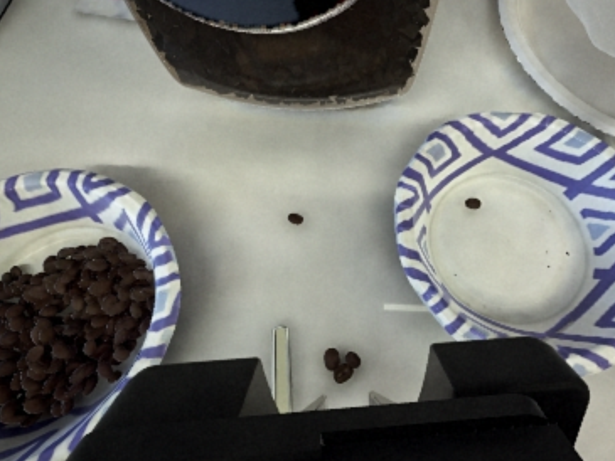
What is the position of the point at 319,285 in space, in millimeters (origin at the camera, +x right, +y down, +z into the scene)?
(9, 34, 194)

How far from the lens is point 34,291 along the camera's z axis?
0.653ft

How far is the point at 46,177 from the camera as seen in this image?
0.19 meters

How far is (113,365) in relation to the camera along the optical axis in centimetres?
19.4

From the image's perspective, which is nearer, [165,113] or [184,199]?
[184,199]

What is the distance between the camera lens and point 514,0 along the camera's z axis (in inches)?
8.66

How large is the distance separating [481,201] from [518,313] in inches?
2.93

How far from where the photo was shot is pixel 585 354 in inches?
5.22

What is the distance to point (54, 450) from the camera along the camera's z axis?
0.15m

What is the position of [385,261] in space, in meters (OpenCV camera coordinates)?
(0.050, 0.020, 0.194)

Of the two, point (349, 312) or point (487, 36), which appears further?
point (487, 36)

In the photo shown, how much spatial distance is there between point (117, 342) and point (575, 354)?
9.13 inches

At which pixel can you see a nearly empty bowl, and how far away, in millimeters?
(610, 268), 159 millimeters

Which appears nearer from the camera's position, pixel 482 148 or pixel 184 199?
pixel 482 148

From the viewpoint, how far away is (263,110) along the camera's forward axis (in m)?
0.24

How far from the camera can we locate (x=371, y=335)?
0.18 meters

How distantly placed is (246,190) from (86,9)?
0.21m

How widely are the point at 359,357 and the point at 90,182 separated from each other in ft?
0.58
